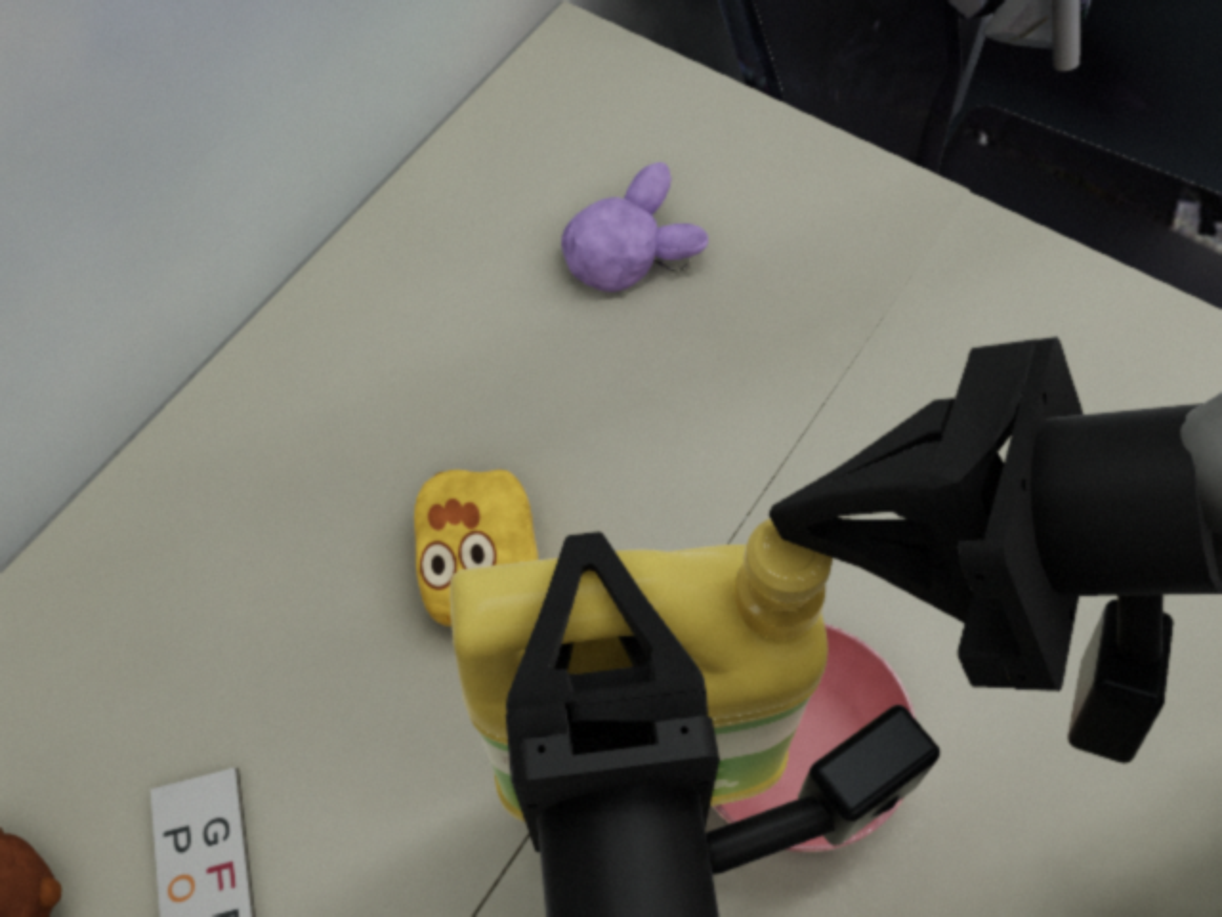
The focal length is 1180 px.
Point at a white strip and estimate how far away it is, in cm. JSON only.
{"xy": [195, 851], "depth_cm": 69.0}
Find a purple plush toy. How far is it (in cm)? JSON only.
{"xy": [600, 253], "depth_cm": 84.9}
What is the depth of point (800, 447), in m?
0.817
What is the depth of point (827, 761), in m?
0.393
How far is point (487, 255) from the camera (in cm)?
89.9
